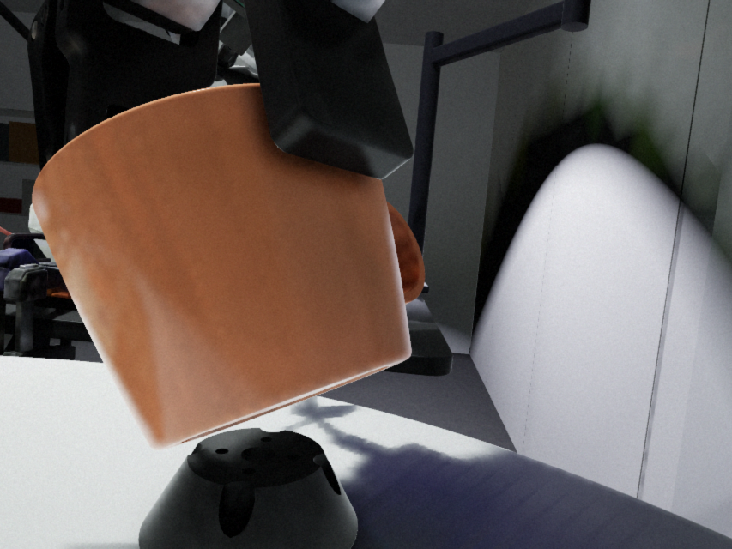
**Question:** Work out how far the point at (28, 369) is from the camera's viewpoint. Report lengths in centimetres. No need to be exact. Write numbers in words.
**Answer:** thirty-four centimetres

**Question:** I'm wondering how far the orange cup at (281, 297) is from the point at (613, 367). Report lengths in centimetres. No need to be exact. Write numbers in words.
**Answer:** one hundred eighty-four centimetres

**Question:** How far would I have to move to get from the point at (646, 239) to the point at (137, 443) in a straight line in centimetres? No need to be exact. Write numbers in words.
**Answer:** one hundred sixty centimetres

